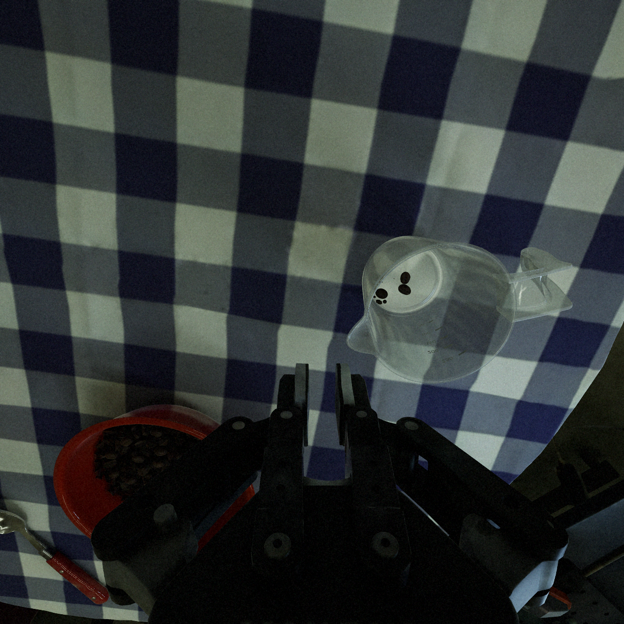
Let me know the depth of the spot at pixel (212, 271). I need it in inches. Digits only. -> 11.0
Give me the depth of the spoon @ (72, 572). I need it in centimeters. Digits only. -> 39.9
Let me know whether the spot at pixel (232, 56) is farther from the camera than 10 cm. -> Yes.
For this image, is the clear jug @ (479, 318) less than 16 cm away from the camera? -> No.
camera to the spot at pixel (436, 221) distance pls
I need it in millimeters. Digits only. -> 262
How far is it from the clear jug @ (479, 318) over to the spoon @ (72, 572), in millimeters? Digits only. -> 499
